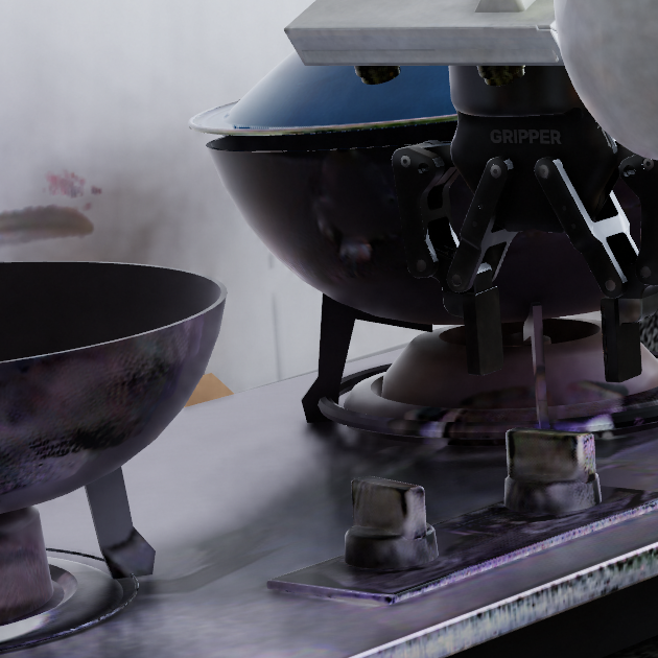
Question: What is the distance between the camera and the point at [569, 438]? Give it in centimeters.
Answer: 156 centimetres

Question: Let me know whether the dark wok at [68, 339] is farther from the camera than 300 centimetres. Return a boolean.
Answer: False

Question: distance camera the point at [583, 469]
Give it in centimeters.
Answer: 156 centimetres

